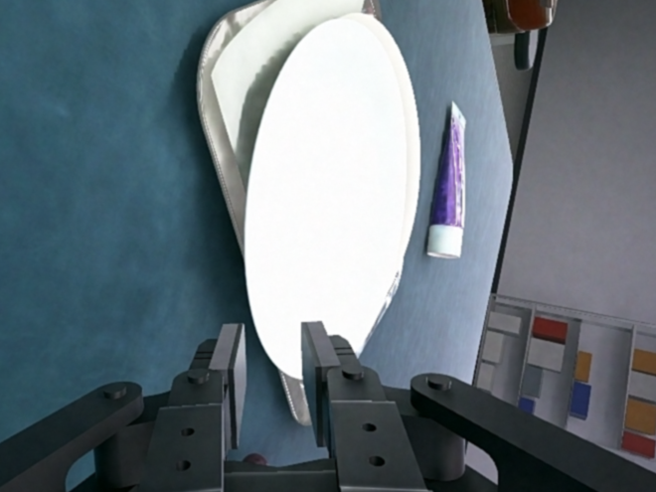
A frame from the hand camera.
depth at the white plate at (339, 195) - 11.5 inches
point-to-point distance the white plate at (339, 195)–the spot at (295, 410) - 5.3 inches
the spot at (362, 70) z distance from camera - 11.0 inches
